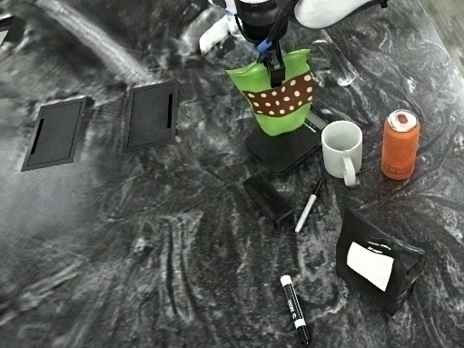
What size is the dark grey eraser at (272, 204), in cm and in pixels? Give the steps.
Real size ≈ 12.8 cm
Edges: (249, 176), (286, 222)
Apparent size = sqrt((286 - 249)^2 + (222 - 176)^2) = 59 px
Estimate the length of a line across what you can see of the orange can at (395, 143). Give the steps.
Real size ≈ 6.1 cm
Edges: (383, 142), (416, 146)
Apparent size = sqrt((416 - 383)^2 + (146 - 142)^2) = 33 px
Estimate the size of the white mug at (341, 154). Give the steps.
Real size ≈ 12.1 cm
Edges: (341, 120), (341, 178)
Apparent size = 178 - 120 = 58 px
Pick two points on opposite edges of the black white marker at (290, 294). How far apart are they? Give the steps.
Real size ≈ 9.0 cm
Edges: (284, 275), (300, 325)
Apparent size = sqrt((300 - 284)^2 + (325 - 275)^2) = 52 px
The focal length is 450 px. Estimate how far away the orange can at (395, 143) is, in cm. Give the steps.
Depth = focal length * real size / apparent size = 450 * 6.1 / 33 = 83.2 cm
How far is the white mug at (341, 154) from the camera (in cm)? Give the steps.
Depth = focal length * real size / apparent size = 450 * 12.1 / 58 = 93.9 cm
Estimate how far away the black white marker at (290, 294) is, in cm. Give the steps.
Depth = focal length * real size / apparent size = 450 * 9.0 / 52 = 77.9 cm
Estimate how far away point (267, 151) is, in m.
0.99
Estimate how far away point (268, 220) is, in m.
0.91
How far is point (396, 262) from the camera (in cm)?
65.4
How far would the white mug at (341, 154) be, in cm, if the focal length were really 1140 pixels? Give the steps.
Depth = focal length * real size / apparent size = 1140 * 12.1 / 58 = 237.8 cm
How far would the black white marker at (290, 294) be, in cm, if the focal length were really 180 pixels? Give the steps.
Depth = focal length * real size / apparent size = 180 * 9.0 / 52 = 31.2 cm
